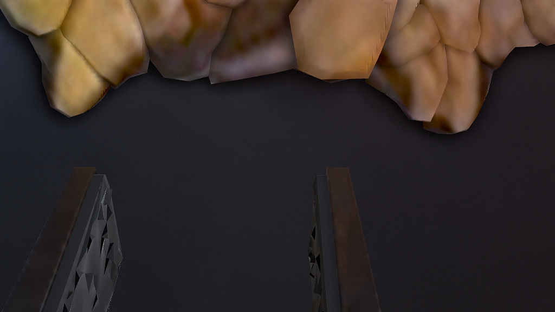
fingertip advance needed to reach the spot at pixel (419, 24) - 16 centimeters
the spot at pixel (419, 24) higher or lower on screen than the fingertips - higher
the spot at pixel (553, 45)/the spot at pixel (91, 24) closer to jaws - the spot at pixel (91, 24)
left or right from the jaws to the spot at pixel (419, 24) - right
